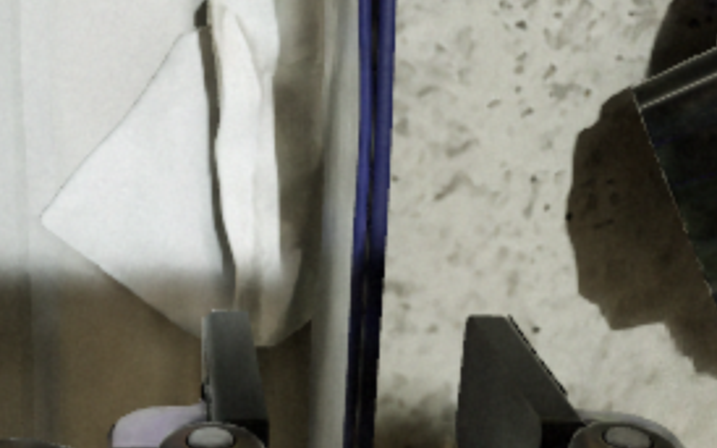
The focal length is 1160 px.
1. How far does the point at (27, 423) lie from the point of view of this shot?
21.4 centimeters
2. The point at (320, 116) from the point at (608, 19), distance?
7.1 centimeters
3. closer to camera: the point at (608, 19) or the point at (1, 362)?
the point at (1, 362)
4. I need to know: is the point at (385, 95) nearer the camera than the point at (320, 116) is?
yes
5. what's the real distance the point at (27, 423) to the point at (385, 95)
10.0 centimeters
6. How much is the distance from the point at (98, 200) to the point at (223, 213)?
2.3 centimeters
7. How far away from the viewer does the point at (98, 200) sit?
20.2 centimeters
